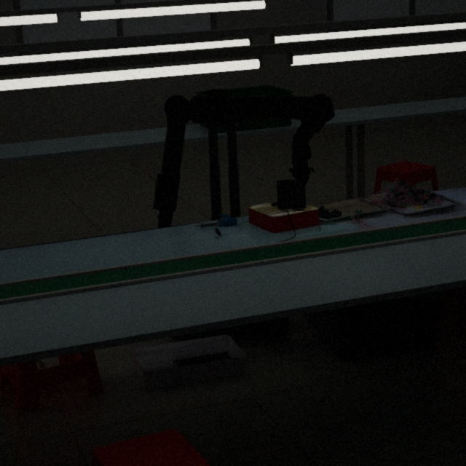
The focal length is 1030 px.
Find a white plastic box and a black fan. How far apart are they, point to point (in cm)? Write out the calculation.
White plastic box: at (148, 360), depth ≈ 489.0 cm
Black fan: at (295, 198), depth ≈ 438.1 cm
Gap across the image ≈ 101.2 cm
Depth gap = 489.0 - 438.1 = 50.9 cm
Straight-line distance = √(gap across the image² + depth gap²) = √(101.2² + 50.9²) = 113.3 cm
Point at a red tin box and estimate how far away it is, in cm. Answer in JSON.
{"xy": [266, 221], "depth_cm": 430.4}
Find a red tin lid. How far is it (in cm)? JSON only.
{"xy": [267, 210], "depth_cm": 438.8}
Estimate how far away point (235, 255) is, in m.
3.968
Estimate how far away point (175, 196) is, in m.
4.812
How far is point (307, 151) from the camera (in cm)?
444.7
